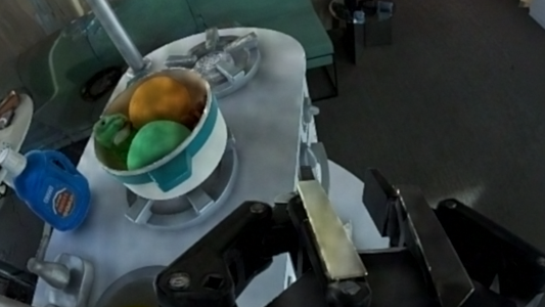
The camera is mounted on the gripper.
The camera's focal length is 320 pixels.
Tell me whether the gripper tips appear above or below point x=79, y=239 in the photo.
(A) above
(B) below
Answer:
A
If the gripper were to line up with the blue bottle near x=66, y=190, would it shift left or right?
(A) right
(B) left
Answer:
B
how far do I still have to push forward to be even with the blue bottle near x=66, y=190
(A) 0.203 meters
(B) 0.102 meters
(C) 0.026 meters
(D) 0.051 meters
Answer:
B
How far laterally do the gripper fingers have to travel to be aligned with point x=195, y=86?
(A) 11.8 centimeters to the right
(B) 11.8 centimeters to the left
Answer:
B
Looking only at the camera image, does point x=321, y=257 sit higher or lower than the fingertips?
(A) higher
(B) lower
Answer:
B
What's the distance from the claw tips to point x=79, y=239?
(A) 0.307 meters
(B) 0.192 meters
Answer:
A
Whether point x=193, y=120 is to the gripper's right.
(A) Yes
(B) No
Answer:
B
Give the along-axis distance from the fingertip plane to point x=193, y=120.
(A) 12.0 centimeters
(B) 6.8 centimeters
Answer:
A
